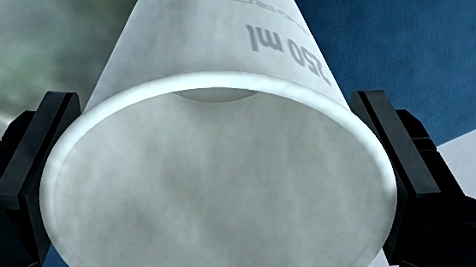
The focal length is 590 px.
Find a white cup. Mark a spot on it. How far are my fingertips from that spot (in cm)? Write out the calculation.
Where the fingertips would meet: pixel (214, 110), depth ≈ 15.6 cm
White cup: pixel (181, 168), depth ≈ 17.7 cm
Forward = object depth − fingertip depth = 17.7 − 15.6 = 2.1 cm
Right of the fingertips ≈ -0.9 cm
Down from the fingertips ≈ 1.9 cm
Distance = √(forward² + right² + down²) = √(2.1² + (-0.9)² + 1.9²) = 3.0 cm
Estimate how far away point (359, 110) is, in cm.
14.4
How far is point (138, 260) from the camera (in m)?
0.149
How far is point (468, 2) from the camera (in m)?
0.350
